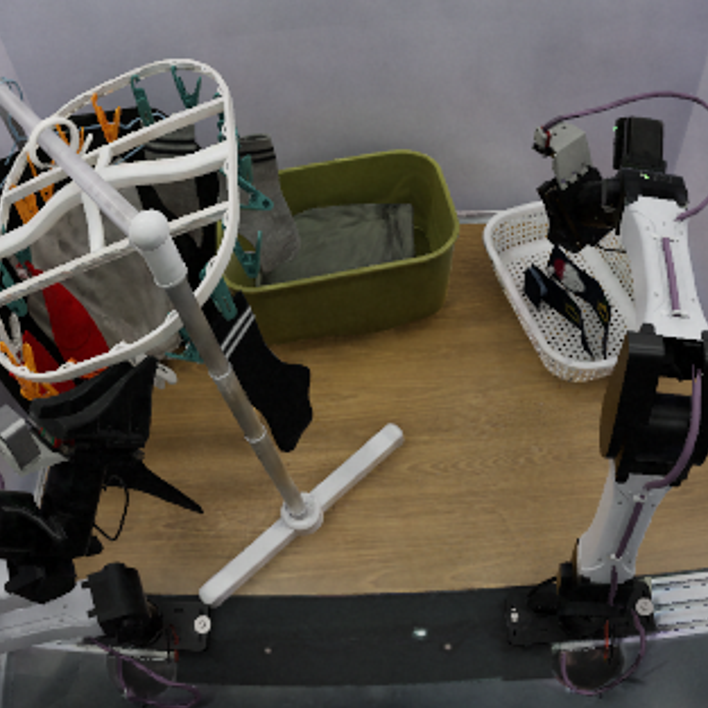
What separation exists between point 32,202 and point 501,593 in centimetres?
81.3

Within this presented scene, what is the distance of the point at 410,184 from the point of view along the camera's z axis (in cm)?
115.8

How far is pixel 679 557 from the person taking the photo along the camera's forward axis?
80.1 cm

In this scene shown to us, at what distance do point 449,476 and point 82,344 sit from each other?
0.57m

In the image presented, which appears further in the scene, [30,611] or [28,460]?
[30,611]

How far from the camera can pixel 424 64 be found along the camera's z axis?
1.01m

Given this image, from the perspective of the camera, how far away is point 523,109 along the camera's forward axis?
1.06 m

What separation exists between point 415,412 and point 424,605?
0.989 ft

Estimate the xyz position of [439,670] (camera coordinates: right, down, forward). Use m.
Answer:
(0.102, 0.406, 0.766)

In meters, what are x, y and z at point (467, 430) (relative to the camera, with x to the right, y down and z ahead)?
(0.170, 0.116, 0.968)

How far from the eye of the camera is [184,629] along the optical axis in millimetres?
830

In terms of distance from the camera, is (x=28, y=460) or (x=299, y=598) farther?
(x=299, y=598)

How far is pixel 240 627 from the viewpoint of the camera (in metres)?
0.84

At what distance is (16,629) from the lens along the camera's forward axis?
26.82 inches

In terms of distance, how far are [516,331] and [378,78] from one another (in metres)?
0.49

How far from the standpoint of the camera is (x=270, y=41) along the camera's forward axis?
982 millimetres

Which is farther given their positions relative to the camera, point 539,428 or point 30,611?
point 539,428

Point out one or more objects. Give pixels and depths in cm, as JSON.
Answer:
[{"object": "white oval clip hanger", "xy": [220, 295], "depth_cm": 63.3}, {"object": "metal clothes rack", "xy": [304, 519], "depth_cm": 88.8}]
